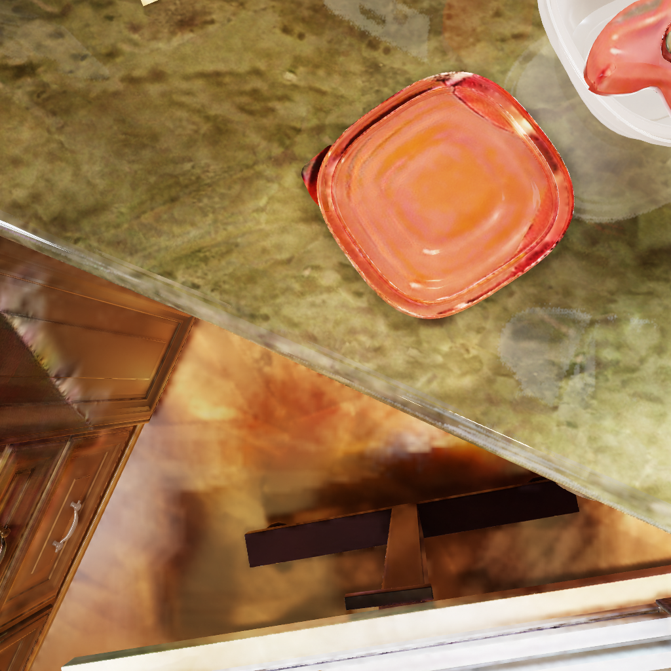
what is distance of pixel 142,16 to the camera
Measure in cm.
51.2
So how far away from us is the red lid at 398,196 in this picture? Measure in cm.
47.0
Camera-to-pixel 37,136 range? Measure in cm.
51.3
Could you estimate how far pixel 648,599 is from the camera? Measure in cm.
54.4
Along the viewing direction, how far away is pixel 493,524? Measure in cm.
123.0
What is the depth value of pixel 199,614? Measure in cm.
138.0
